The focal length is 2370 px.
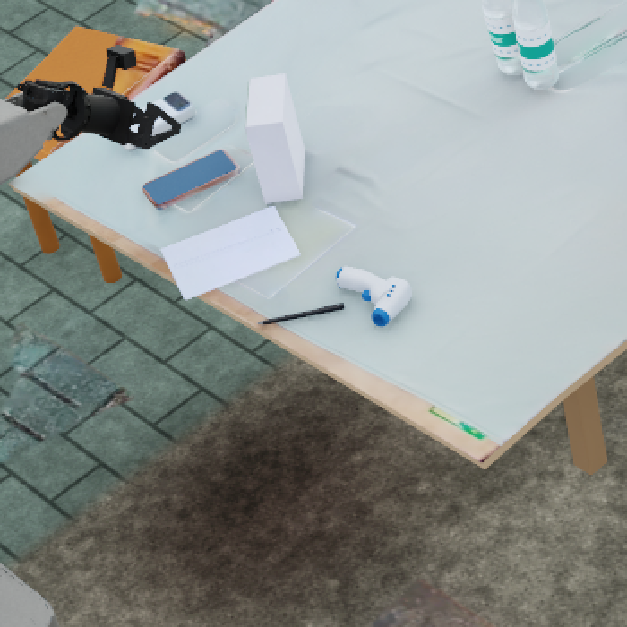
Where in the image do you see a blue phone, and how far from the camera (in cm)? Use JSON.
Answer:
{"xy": [205, 174], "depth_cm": 426.0}

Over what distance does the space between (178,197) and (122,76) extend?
2.334ft

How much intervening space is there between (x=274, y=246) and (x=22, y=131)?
808 mm

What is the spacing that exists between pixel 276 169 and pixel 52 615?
2.820 feet

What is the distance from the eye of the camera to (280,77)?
4156mm

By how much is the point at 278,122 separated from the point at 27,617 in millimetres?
936

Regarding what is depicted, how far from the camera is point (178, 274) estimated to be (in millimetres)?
4074

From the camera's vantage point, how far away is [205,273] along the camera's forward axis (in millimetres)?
4064

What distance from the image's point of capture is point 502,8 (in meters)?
4.211

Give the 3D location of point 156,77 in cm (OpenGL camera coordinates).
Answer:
(-31.7, 47.7, -481.0)

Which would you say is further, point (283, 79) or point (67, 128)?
point (283, 79)

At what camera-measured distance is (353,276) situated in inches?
154.81

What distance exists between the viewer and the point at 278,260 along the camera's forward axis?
405.0cm

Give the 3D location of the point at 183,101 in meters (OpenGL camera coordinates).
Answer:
(-0.241, 0.394, -4.412)

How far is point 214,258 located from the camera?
4.088m

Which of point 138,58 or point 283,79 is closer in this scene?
point 283,79

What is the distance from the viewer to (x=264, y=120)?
4.070m

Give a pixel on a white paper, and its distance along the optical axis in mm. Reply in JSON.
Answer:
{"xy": [231, 248], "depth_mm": 4100}

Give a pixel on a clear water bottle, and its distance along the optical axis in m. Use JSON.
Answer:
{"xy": [534, 36], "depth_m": 4.191}

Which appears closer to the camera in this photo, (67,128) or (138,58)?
(67,128)
